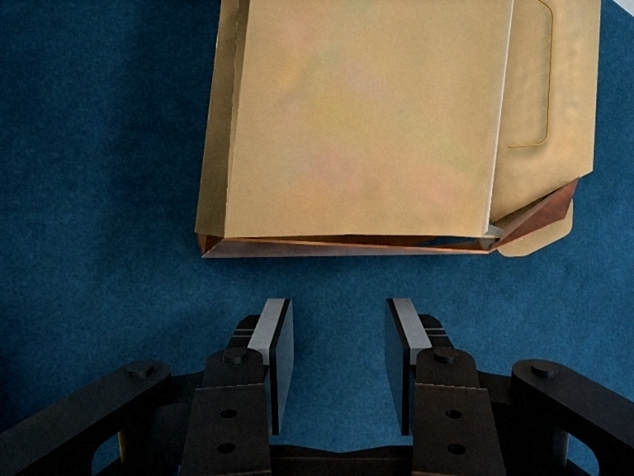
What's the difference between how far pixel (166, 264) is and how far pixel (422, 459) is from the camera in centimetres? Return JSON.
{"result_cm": 12.2}
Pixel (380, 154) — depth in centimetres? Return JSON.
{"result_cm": 12.7}
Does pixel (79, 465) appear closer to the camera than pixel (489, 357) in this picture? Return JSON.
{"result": true}
